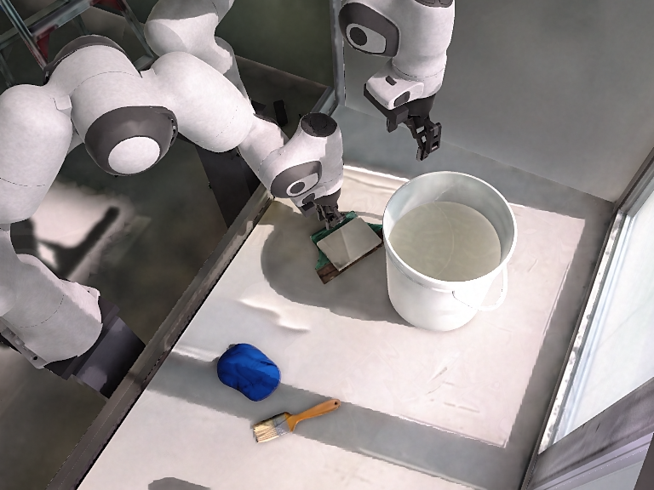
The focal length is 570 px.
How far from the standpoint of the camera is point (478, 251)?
113.6 centimetres

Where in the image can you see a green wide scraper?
(325, 276)

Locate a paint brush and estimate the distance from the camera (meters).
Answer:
(275, 422), 1.151 meters

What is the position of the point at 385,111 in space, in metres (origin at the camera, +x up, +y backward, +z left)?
(0.226, -0.956, -0.098)

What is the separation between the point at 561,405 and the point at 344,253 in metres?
0.56

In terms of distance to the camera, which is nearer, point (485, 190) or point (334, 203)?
point (485, 190)

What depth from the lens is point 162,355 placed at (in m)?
1.25

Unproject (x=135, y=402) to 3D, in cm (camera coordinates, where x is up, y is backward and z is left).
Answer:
(-34.1, -122.4, 41.3)

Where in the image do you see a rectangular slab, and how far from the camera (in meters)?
(345, 248), 1.339 meters

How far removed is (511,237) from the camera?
41.81 inches

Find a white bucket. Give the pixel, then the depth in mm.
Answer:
(461, 245), 1146 mm

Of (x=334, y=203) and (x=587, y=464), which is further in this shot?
(x=334, y=203)

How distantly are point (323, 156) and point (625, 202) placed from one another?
0.72 m

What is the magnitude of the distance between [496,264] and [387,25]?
1.692ft

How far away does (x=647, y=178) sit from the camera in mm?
1195

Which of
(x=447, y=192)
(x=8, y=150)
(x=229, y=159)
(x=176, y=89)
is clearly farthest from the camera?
(x=229, y=159)

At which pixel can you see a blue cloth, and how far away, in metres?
(243, 373), 1.170 metres

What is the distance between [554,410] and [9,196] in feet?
3.29

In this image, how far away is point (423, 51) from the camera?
86.7cm

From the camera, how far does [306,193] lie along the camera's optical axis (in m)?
1.16

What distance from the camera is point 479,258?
1.13 m

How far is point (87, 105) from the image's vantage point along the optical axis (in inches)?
28.44
